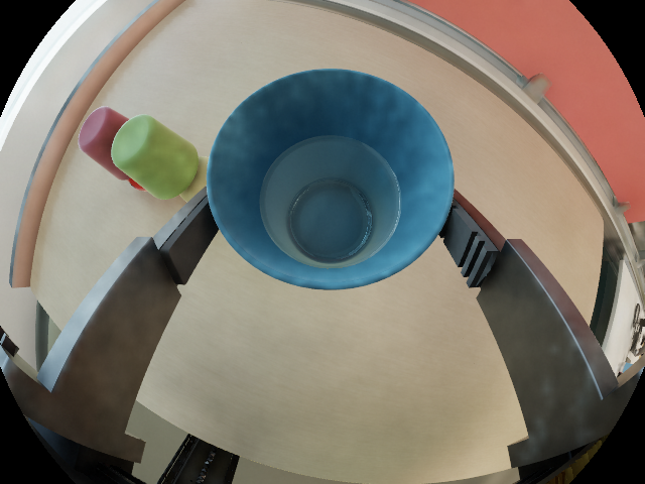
In the actual world, the blue plastic cup at 323,207 is how far from the green plastic cup at 166,157? Measure in mm. Around 178 mm
Please give distance of the spot at 447,69 from the spot at 520,144. Measure in mm. Around 235 mm
Depth reading at the blue plastic cup at 323,207? Measure in mm. Around 100 mm
Which is the more faraway one, the green plastic cup at 166,157 or the spot at 269,437? The spot at 269,437
Work out whether the spot at 191,159 or the spot at 447,69 is the more distant one. The spot at 447,69
At what distance from the camera does the spot at 266,371 appear? Measure in mm. Around 305 mm
Using depth, how far is the spot at 416,282 from the spot at 269,437? Measure in mm. Around 350 mm
What's the depth to the spot at 449,461? Measure in mm. Around 314 mm
